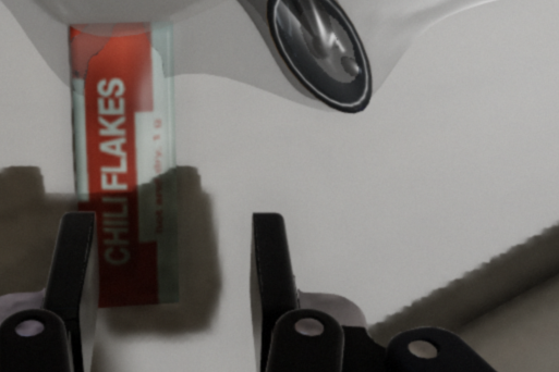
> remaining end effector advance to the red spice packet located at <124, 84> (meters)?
Approx. 0.036m.
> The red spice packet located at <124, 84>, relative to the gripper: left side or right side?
Left.
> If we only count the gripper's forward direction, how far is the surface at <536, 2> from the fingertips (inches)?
Approx. 1.8in.
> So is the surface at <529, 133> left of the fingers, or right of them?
Right.
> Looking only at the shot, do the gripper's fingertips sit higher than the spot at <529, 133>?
No.
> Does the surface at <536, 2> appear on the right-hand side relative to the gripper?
Yes.
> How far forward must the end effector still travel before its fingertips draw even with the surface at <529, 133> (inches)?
Approx. 1.5in.
